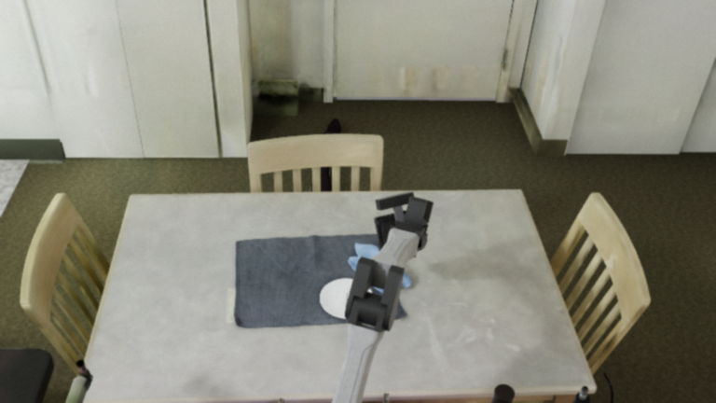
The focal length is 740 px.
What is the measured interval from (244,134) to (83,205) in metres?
0.805

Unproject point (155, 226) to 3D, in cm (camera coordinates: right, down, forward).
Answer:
(-58.0, 7.1, 211.5)

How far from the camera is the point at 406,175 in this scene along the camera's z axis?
3583 millimetres

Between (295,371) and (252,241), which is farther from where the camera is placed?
(252,241)

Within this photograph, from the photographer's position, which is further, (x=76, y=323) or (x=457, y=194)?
(x=457, y=194)

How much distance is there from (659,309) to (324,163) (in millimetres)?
1563

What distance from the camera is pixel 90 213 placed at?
129.56 inches

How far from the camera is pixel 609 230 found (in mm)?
2000

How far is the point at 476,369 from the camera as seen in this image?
176.0 cm

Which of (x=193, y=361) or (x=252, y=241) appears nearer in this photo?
(x=193, y=361)

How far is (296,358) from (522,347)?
1.823 ft

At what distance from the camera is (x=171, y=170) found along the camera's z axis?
3.553 metres

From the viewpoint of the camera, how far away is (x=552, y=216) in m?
3.381

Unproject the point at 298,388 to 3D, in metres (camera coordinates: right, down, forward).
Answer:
(-0.136, 0.430, 1.701)

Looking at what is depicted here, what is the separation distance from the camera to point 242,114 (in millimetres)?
3489

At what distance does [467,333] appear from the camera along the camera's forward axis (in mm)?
1846
